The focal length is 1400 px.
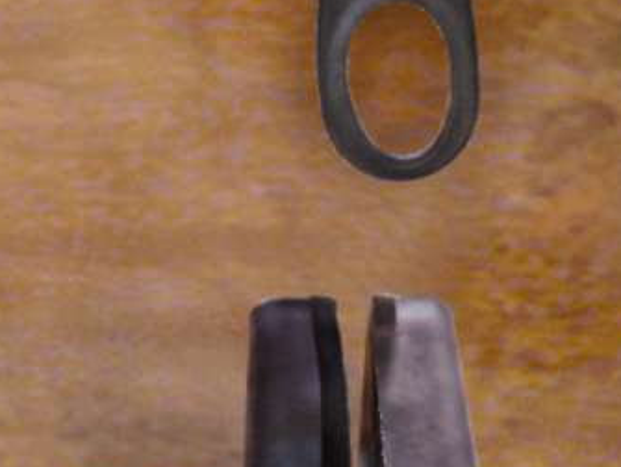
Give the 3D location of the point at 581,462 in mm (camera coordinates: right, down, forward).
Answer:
(50, 42, 258)

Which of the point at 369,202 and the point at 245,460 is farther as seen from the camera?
the point at 369,202

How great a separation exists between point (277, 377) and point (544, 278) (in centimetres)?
15.3

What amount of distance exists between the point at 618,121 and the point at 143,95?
0.262 feet

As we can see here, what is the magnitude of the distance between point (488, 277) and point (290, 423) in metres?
0.154

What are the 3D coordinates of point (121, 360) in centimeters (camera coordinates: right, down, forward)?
(-3.4, 2.3, 25.4)

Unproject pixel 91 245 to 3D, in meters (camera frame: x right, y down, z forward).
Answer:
(-0.039, 0.002, 0.247)

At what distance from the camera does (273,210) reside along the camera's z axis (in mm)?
244

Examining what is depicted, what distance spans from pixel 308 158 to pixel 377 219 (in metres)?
0.016

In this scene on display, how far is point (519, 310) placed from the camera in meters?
0.248

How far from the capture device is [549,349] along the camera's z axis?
25.0cm

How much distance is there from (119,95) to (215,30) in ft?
0.066

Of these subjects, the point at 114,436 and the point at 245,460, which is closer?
the point at 245,460

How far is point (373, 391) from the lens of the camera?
0.099 m

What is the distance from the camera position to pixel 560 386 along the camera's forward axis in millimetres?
253

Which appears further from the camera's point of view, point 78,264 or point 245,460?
point 78,264

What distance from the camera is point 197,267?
0.248 m

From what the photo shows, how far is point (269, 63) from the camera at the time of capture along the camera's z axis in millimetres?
235

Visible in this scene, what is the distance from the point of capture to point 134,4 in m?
0.232

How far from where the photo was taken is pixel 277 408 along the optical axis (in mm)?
97

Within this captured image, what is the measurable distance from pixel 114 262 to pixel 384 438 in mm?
158
